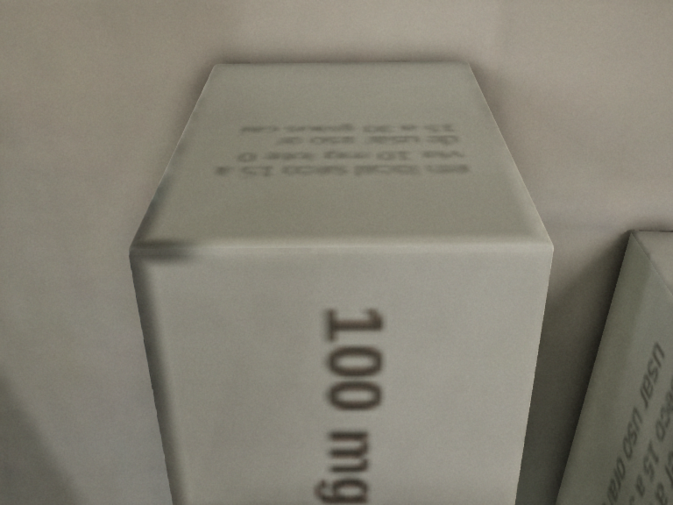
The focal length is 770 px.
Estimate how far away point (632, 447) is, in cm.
10.9
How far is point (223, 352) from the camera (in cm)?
6.5
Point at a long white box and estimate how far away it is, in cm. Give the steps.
Position in the image: (392, 281)
Opposite edges: (133, 283), (548, 283)
Size in pixels = 548 - 133 = 415 px
Actual size ≈ 3.3 cm
Depth = focal length * actual size / size in pixels = 770 * 3.3 / 415 = 6.1 cm
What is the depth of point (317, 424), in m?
0.069
